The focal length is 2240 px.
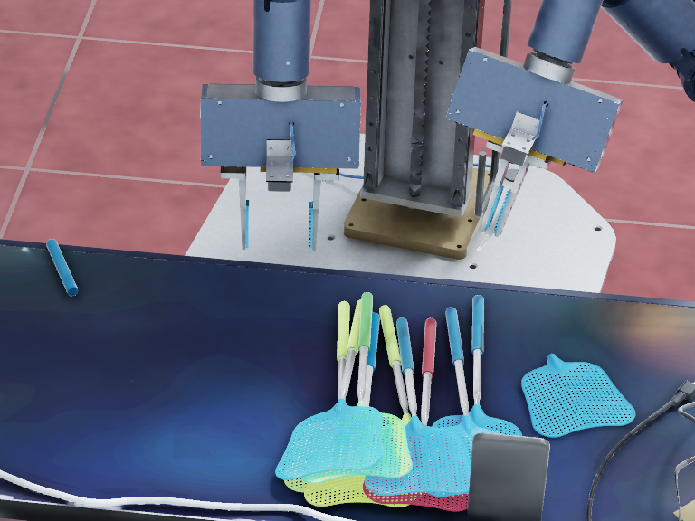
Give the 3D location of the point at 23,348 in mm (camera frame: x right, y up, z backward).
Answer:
(-335, -91, -2314)

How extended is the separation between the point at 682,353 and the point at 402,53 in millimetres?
703

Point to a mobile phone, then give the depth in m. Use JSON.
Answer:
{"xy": [497, 467], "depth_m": 2.041}

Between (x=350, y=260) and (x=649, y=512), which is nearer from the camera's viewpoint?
(x=649, y=512)

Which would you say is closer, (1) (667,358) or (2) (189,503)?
(2) (189,503)

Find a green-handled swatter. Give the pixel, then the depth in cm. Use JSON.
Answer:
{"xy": [404, 434], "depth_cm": 217.8}

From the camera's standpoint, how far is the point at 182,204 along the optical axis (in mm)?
3706

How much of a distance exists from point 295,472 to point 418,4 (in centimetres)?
86.2

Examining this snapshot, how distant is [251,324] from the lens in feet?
7.73

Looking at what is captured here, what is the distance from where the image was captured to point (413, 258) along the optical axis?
294.1 cm

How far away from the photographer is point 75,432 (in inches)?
87.14

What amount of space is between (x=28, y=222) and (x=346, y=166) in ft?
4.88

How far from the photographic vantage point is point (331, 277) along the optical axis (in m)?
2.42

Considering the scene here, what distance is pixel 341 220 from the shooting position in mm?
3004

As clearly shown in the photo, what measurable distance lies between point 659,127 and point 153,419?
1.89m

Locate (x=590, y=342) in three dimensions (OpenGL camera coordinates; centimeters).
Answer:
(25.5, -8.6, -234.6)

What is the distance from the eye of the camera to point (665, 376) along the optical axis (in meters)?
2.30

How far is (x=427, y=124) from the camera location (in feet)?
9.58

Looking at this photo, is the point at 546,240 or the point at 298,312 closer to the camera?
the point at 298,312

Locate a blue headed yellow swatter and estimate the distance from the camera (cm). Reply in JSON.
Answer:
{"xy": [334, 412], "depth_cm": 221.4}
